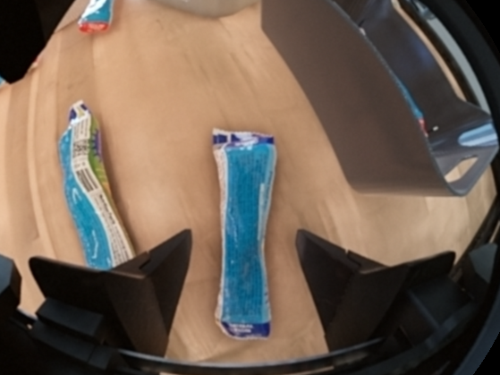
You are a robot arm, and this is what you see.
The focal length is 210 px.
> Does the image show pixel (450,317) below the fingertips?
yes
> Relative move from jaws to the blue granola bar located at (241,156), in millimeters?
2 to the left, 41 up, 19 forward
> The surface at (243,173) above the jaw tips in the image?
yes
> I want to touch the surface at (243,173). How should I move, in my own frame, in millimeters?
1 to the left, 32 up, 15 forward
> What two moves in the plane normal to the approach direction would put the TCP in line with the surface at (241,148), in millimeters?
1 to the left, 45 up
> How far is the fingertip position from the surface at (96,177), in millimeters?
97
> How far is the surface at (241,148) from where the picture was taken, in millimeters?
118
